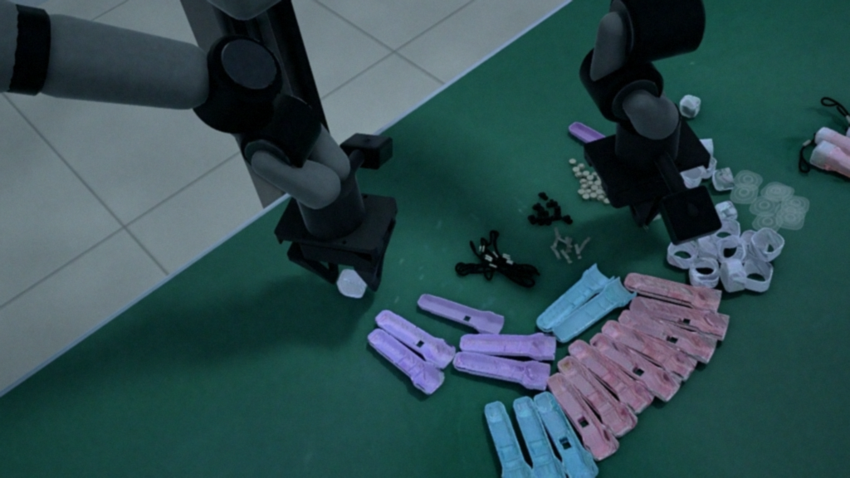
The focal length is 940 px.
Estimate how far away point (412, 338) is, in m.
0.906
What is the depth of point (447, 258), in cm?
96.9
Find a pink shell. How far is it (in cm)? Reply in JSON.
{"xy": [674, 314], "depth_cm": 88.4}
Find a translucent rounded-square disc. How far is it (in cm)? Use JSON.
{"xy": [790, 209], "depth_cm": 93.8}
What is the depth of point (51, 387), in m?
0.931
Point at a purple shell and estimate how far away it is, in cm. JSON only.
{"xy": [511, 370], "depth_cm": 86.7}
